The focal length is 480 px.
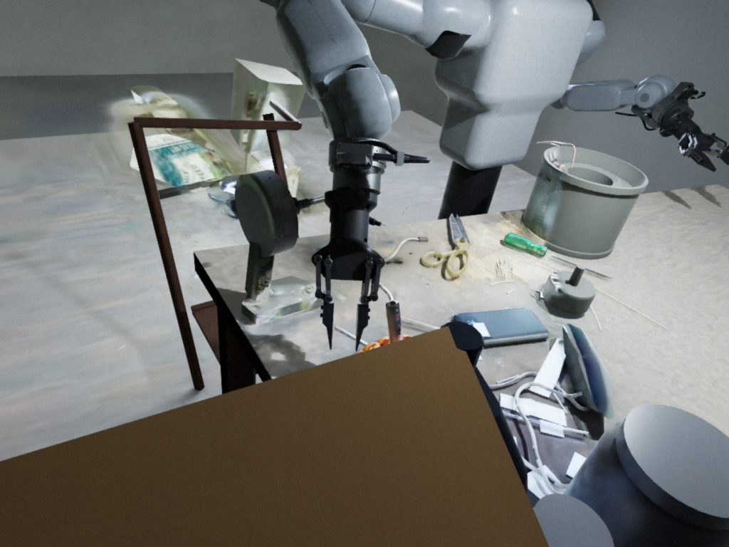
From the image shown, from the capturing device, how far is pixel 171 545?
0.616ft

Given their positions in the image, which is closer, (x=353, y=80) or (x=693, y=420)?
(x=693, y=420)

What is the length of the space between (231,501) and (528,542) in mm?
141

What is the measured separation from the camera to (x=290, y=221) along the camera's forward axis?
0.623 meters

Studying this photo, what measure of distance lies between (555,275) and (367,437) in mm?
666

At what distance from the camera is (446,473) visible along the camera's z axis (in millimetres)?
246

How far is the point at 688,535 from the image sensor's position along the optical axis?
362 millimetres

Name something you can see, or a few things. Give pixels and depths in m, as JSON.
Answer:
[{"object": "grey curved shell", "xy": [599, 397], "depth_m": 0.607}, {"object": "grey round metal housing", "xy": [588, 193], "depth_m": 0.901}, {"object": "dark grey power bank", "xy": [500, 320], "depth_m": 0.754}, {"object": "brown chair", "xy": [266, 123], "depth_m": 1.477}, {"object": "long white strip", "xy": [546, 375], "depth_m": 0.675}, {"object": "yellow handled scissors", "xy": [458, 227], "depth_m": 0.996}]

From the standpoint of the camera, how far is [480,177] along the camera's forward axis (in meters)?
1.210

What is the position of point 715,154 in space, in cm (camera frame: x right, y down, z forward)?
(85.2, -29.0, 115.4)

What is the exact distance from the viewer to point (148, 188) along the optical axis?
1.392 meters

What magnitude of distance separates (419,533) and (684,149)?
123.0cm

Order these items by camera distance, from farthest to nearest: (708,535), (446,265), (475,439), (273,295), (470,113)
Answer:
(470,113)
(446,265)
(273,295)
(708,535)
(475,439)

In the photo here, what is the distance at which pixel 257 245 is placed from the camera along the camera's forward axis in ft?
2.204

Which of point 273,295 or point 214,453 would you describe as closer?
point 214,453

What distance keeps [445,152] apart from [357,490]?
107.8 centimetres

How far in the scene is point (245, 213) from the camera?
2.206 feet

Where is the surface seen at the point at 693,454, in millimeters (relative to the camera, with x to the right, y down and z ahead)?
(270, 148, 390)
